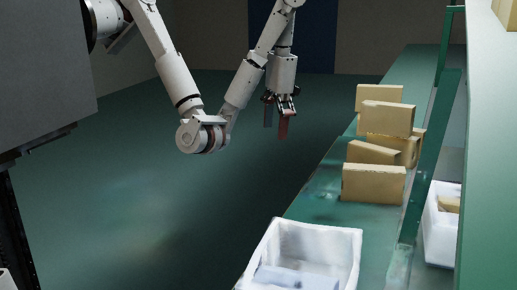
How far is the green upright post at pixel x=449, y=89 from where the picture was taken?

2.9 feet

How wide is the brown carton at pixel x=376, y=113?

0.4 feet

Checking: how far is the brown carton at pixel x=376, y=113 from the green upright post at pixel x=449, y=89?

2.1 feet

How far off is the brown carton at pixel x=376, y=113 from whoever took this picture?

5.0 feet

